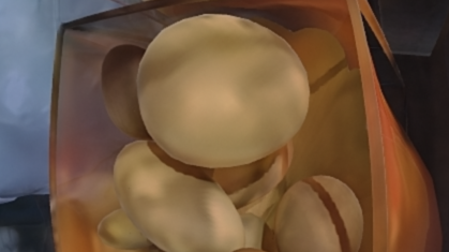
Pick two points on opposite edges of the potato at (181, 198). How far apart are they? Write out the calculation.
Real span: about 4.4 cm
Endpoints: (147, 238), (205, 172)
Span in the image = sqrt((205 - 147)^2 + (238 - 172)^2) = 88 px
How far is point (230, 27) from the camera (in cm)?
11.1
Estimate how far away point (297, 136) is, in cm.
19.5
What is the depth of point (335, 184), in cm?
15.0
